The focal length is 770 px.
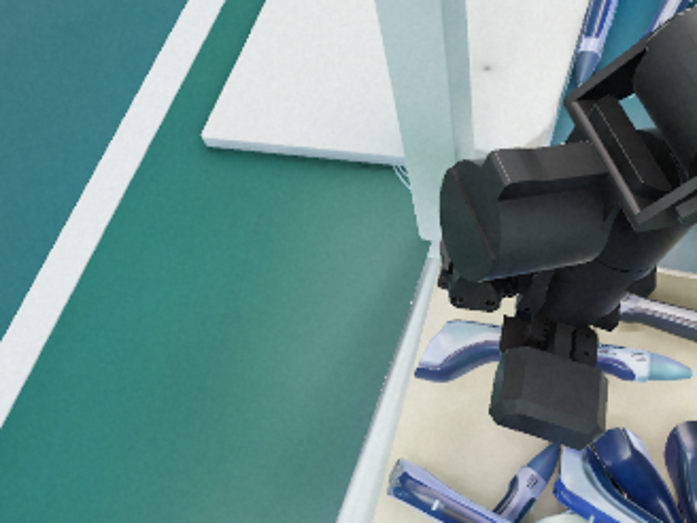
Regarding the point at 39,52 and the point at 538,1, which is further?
the point at 39,52

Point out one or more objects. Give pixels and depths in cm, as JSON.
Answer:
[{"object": "pen", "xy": [453, 356], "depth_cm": 52.2}]

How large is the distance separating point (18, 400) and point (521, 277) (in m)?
0.47

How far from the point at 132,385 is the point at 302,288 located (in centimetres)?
16.6

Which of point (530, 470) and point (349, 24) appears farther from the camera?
point (349, 24)

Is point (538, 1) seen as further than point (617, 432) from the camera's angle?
Yes

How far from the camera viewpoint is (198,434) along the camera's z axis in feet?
2.04

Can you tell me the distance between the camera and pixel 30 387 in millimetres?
670

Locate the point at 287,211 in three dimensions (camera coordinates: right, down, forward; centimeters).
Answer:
(-5.5, -4.5, 70.6)

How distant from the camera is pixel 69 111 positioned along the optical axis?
0.81m

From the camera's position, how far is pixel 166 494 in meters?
0.60

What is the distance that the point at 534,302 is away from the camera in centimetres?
43.4

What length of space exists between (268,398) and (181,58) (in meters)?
0.39

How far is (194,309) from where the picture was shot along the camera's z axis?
0.68 meters

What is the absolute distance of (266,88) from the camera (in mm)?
757

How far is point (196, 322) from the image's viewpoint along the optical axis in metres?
0.67

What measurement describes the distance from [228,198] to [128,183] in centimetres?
10.6

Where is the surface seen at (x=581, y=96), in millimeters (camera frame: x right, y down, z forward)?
(108, -76, 356)
